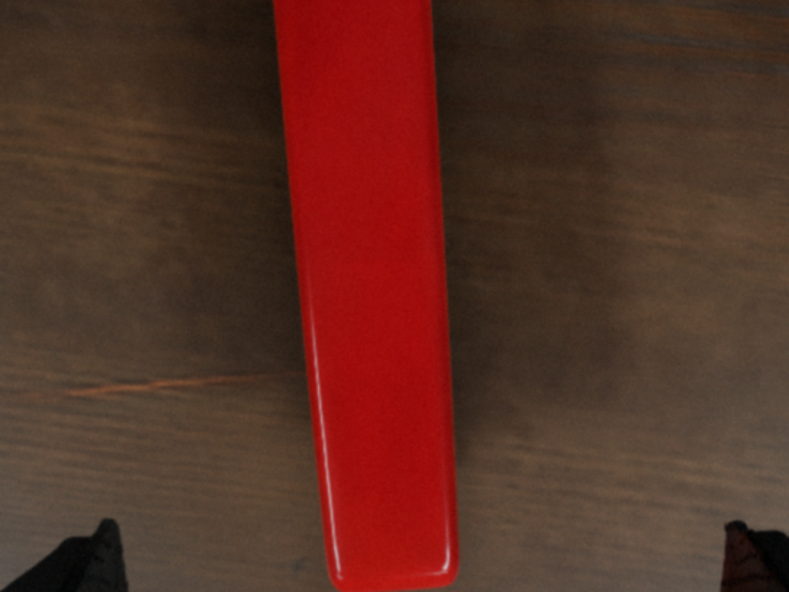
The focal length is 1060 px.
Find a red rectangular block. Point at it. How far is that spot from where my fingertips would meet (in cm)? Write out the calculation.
Where the fingertips would meet: at (425, 585), depth ≈ 9.4 cm
Red rectangular block: at (339, 187), depth ≈ 15.0 cm
Ahead = object depth − fingertip depth = 15.0 − 9.4 = 5.6 cm
Right of the fingertips ≈ -1.2 cm
Down from the fingertips ≈ -3.6 cm
Distance = √(ahead² + right² + down²) = √(5.6² + (-1.2)² + (-3.6)²) = 6.8 cm
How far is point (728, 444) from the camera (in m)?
0.192
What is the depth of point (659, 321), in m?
0.189
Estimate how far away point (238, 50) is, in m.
0.183
